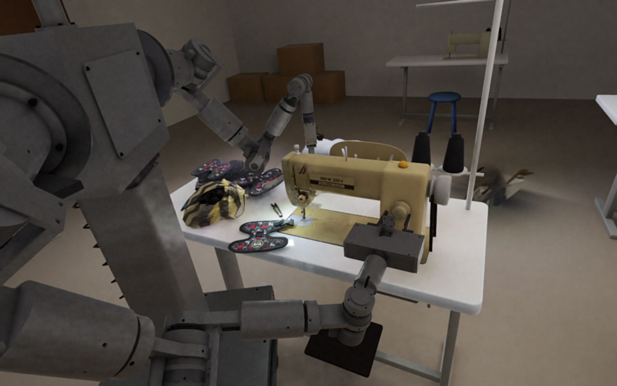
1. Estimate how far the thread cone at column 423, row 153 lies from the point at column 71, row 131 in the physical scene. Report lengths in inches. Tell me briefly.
Around 36.2 inches.
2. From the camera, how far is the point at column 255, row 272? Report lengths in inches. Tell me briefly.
About 79.7 inches from the camera.
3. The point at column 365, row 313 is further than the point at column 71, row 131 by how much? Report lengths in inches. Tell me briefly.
About 4.1 inches further away.
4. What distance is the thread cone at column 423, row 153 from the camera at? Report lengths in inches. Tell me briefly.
Close to 42.3 inches.
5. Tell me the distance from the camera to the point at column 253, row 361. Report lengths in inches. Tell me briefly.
Somewhere near 41.5 inches.
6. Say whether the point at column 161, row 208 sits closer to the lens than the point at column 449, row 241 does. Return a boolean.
true
